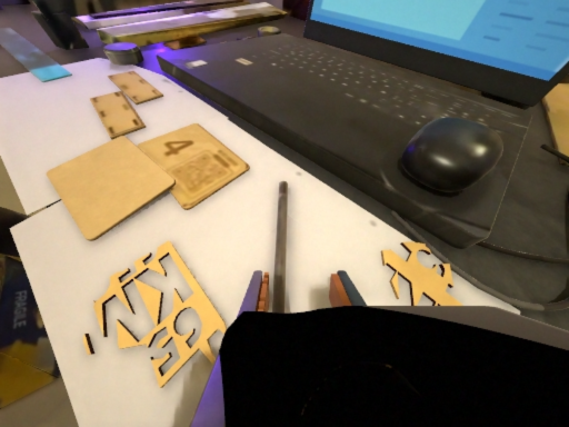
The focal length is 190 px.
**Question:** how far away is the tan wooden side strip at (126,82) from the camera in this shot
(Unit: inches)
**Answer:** approx. 10.3 inches

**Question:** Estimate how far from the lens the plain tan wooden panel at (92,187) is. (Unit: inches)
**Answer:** approx. 6.2 inches

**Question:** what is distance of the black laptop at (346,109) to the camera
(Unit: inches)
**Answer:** approx. 8.4 inches

